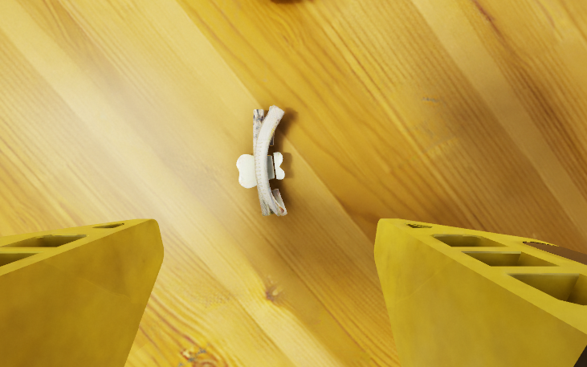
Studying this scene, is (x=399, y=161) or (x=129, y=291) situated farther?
(x=399, y=161)

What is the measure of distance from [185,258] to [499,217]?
0.568ft

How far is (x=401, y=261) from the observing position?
7.3 centimetres

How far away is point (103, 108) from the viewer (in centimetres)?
15.8

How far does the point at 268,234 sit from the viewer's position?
0.166 metres

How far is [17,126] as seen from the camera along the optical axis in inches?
6.27

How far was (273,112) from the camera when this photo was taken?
145mm

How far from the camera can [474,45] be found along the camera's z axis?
6.13 inches

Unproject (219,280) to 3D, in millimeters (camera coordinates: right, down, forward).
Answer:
(-41, 54, 169)

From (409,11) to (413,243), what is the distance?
0.137 metres

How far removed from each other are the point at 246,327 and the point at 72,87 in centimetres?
15.8

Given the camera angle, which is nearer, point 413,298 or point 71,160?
point 413,298

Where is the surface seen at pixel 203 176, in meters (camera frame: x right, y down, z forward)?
(-0.048, -0.004, 0.162)

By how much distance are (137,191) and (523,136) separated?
0.681 feet

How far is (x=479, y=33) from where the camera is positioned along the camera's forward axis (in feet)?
0.508

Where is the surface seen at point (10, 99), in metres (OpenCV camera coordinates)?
(-0.147, -0.043, 0.158)

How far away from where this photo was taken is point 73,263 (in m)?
0.057

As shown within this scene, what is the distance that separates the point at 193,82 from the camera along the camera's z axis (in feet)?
0.515

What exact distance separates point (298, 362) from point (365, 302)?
52 millimetres

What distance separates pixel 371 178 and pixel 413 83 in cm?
5.3
